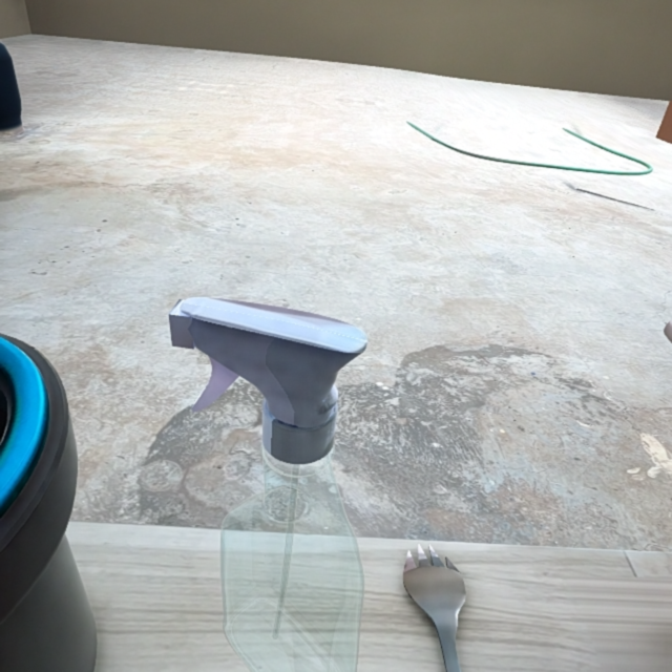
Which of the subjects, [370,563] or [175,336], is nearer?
[175,336]

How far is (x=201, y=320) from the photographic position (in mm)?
220

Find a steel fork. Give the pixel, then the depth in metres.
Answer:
(441, 597), 0.406 metres

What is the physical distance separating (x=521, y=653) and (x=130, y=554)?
0.973ft

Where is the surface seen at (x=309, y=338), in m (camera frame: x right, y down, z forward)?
(-0.011, 0.001, 0.216)

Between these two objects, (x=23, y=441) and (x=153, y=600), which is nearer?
(x=23, y=441)

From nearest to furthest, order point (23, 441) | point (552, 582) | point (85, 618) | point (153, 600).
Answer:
point (23, 441), point (85, 618), point (153, 600), point (552, 582)

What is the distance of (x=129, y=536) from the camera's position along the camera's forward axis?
43.9 centimetres

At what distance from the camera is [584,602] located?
0.42 meters

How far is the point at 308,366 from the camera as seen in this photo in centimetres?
22.0

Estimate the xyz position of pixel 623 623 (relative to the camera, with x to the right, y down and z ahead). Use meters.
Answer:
(0.215, 0.215, 0.413)

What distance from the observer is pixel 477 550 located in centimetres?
45.5

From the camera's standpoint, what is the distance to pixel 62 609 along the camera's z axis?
30.5 centimetres

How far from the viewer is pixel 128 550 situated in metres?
0.43

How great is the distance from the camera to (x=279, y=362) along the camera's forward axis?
0.22 m

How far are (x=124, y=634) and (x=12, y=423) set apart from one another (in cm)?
20.0

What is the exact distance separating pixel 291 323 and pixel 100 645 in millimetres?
293

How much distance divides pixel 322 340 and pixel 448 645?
0.932ft
